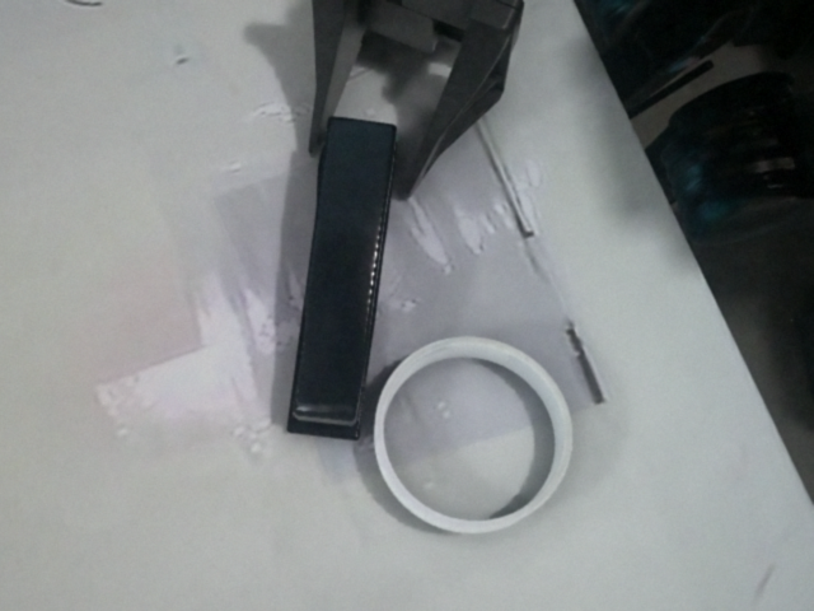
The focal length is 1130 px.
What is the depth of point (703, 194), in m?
0.85
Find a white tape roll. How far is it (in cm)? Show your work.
Location: (553, 400)
Edge pixels: (373, 434), (572, 434)
Size in pixels = 572 - 373 = 199 px
Real size: about 9.7 cm
Distance = focal length * real size / size in pixels = 1130 * 9.7 / 199 = 55.1 cm
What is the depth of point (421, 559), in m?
0.57
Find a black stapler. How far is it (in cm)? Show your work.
Location: (364, 143)
Edge pixels: (323, 437), (362, 119)
Size in pixels = sqrt((362 - 323)^2 + (437 - 119)^2) = 320 px
Real size: about 16.2 cm
Distance = focal length * real size / size in pixels = 1130 * 16.2 / 320 = 57.2 cm
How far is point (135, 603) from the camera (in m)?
0.57
